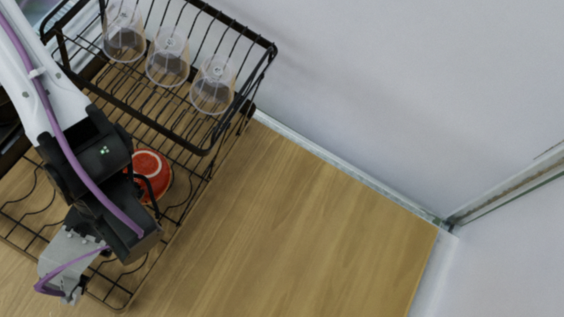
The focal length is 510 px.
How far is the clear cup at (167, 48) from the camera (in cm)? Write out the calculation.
Physical size ~ 8.9 cm
Endpoints: (167, 25), (167, 87)
Apparent size = 87 - 25 = 62 px
Distance = focal length * physical size / apparent size = 510 * 8.9 / 62 = 73.2 cm
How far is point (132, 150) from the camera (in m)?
0.540
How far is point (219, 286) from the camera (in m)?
0.818
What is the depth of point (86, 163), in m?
0.489
